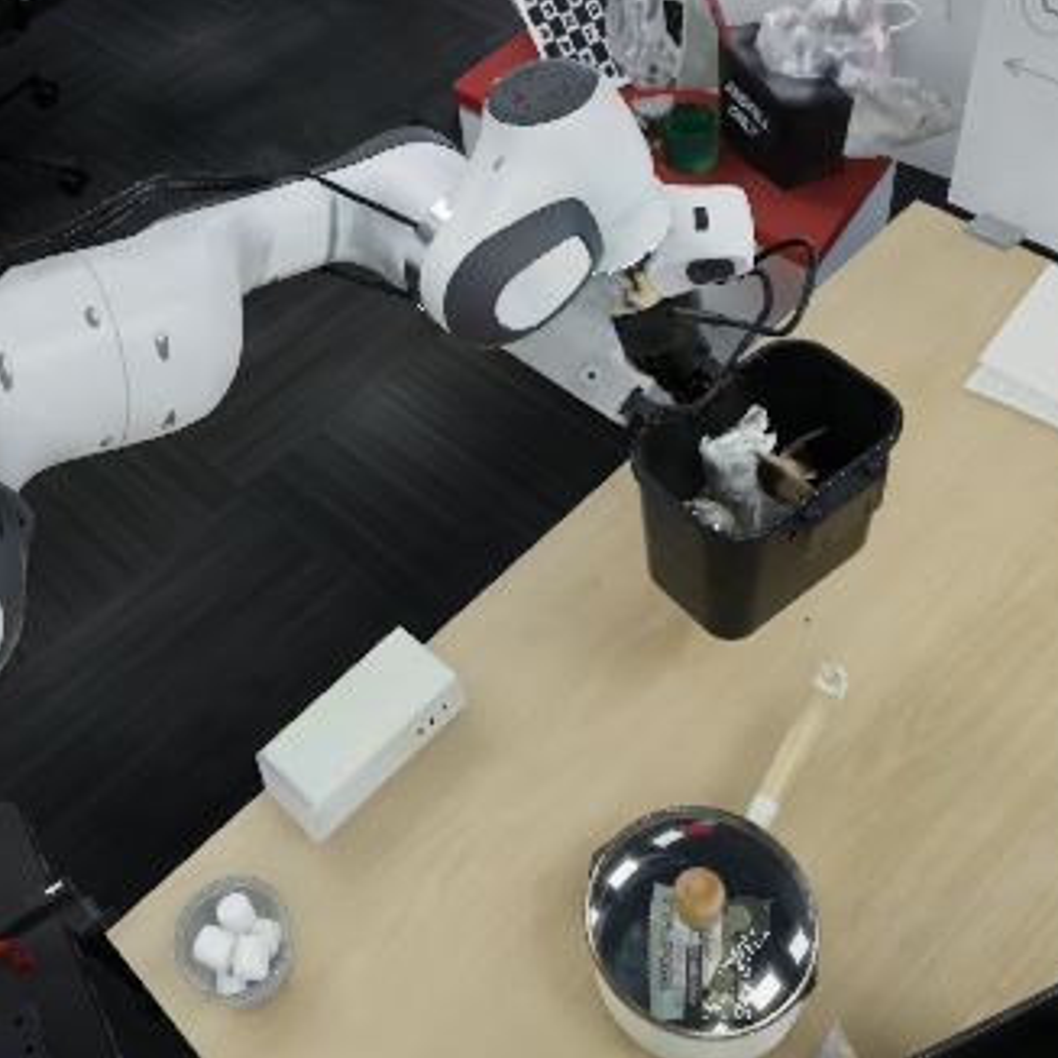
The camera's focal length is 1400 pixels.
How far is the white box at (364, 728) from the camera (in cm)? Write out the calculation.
Real size ≈ 18.1 cm
Endpoints: (281, 803), (439, 661)
Size in the image = sqrt((439 - 281)^2 + (803 - 661)^2) = 212 px
Depth = focal length * real size / size in the image = 1400 * 18.1 / 212 = 119.5 cm
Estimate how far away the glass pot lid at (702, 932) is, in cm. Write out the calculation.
Real size ≈ 16.4 cm
Endpoints: (702, 806), (702, 1038)
Size in the image = 1038 - 806 = 232 px
Depth = focal length * real size / size in the image = 1400 * 16.4 / 232 = 99.0 cm
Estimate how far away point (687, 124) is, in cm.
202.7
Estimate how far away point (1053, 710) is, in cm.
117.4
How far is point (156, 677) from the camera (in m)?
2.23
